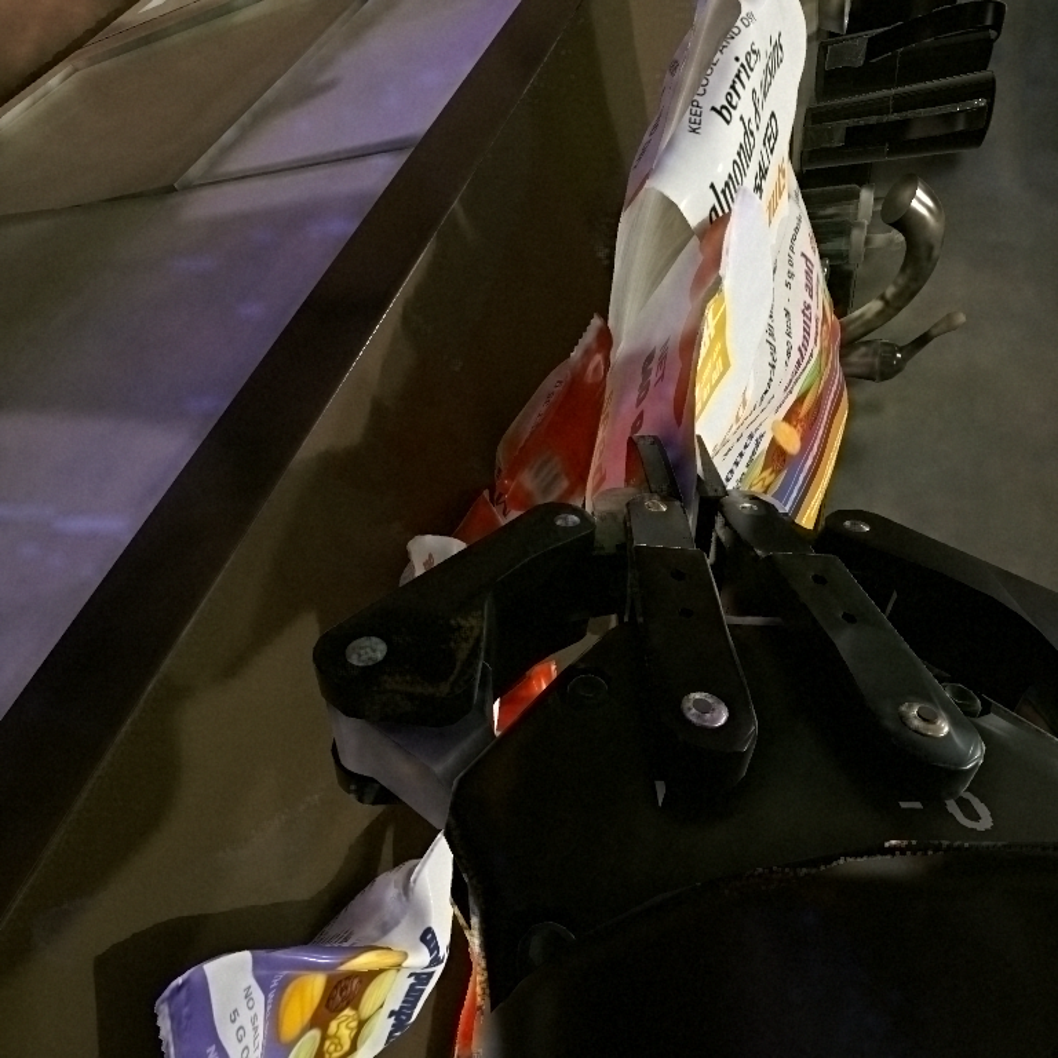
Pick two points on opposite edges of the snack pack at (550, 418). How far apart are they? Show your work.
Actual span: about 3.0 cm
Edges: (520, 412), (598, 429)
Span in pixels = sqrt((598 - 520)^2 + (429 - 412)^2) = 80 px
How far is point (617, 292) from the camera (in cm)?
24.3
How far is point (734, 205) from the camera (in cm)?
15.8
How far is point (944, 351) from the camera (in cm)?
87.3
